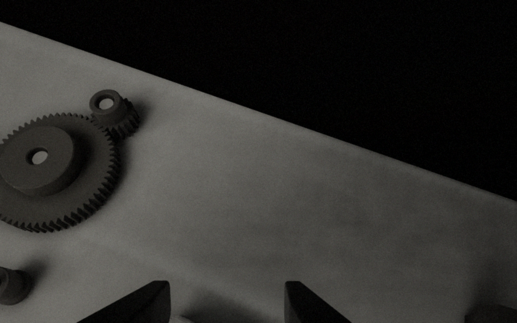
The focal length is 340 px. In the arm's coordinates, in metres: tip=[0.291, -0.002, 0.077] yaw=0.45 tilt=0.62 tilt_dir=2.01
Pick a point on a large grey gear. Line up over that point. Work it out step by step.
Large grey gear: at (29, 195)
Going straight down, the gripper lands at: (237, 311)
Offset right in the picture ≈ -0.099 m
Offset up in the picture ≈ 0.050 m
Picture right, in the arm's axes = (cos(yaw), sin(yaw)) = (cos(0.45), sin(0.45)) = (0.900, 0.435)
Picture up, in the arm's axes = (-sin(yaw), cos(yaw)) = (-0.435, 0.900)
Move = offset right × picture right + offset up × picture up = -0.099 × (0.900, 0.435) + 0.050 × (-0.435, 0.900) = (-0.111, 0.002) m
Target = tip + move = (0.291, -0.002) + (-0.111, 0.002) = (0.180, 0.000) m
Length of the move = √((-0.111)² + 0.002²) = 0.111 m
Lined up before the move (within 0.02 m)? 0.111 ≥ 0.02, so no
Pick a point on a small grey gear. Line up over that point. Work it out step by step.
Small grey gear: at (124, 123)
Going straight down, the gripper lands at: (237, 311)
Offset right in the picture ≈ -0.062 m
Offset up in the picture ≈ 0.091 m
Picture right, in the arm's axes = (cos(yaw), sin(yaw)) = (cos(0.45), sin(0.45)) = (0.900, 0.435)
Picture up, in the arm's axes = (-sin(yaw), cos(yaw)) = (-0.435, 0.900)
Move = offset right × picture right + offset up × picture up = -0.062 × (0.900, 0.435) + 0.091 × (-0.435, 0.900) = (-0.095, 0.055) m
Target = tip + move = (0.291, -0.002) + (-0.095, 0.055) = (0.196, 0.053) m
Length of the move = √((-0.095)² + 0.055²) = 0.110 m
Lined up before the move (within 0.02 m)? 0.110 ≥ 0.02, so no
